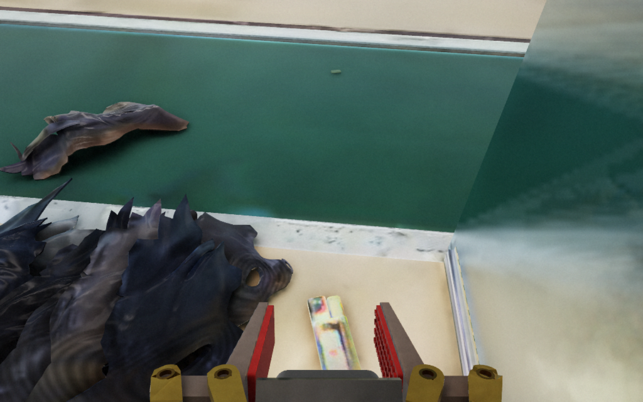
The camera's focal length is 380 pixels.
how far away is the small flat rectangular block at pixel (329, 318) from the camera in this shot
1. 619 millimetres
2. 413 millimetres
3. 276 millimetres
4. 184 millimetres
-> 3
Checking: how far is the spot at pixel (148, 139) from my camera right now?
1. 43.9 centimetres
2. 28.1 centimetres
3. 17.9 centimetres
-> 1
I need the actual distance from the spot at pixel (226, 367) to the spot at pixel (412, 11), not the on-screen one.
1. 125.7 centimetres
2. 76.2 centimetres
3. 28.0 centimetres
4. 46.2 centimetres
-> 2
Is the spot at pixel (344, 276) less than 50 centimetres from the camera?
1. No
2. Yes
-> 2
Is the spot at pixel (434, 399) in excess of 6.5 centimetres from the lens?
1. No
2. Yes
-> 2
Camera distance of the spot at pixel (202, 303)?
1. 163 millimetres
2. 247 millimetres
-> 2
